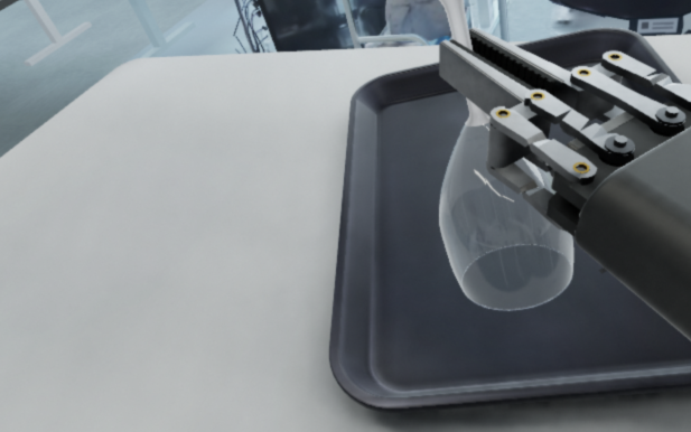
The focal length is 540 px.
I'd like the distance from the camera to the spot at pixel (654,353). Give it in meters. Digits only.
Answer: 0.321
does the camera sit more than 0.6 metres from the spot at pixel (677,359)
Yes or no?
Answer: no
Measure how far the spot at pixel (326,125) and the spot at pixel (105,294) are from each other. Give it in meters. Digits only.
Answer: 0.293
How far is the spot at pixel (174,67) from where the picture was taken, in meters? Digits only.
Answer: 0.880
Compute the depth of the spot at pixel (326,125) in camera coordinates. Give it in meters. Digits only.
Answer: 0.618
